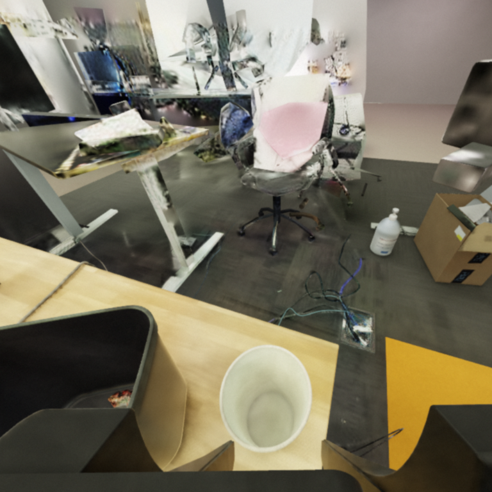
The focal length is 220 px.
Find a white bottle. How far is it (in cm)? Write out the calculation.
Pixel: (387, 227)
Opposite edges: (379, 255), (395, 208)
Size in pixels = √((395 - 379)² + (255 - 208)²) = 50 px
Actual size ≈ 34.9 cm
Depth = focal length · actual size / size in pixels = 220 · 34.9 / 50 = 153.6 cm
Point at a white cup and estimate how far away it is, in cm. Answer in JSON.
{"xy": [275, 398], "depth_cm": 29.6}
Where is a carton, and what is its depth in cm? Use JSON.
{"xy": [462, 223], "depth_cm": 116.7}
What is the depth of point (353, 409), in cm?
88.2
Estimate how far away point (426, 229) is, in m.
1.519
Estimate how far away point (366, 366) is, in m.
1.004
